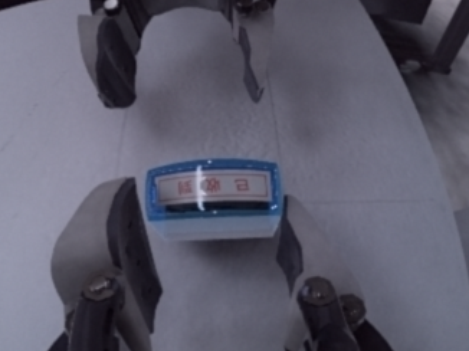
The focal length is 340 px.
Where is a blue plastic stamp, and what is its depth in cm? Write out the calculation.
Position in the image: (177, 213)
Opposite edges: (144, 201), (281, 196)
Size in the image = sqrt((281 - 144)^2 + (201 - 196)^2) = 137 px
Real size: about 4.5 cm
Distance from the camera = focal length * real size / size in the image = 340 * 4.5 / 137 = 11.2 cm
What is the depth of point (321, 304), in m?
0.08
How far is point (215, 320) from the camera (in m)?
0.15
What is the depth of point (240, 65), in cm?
22.1
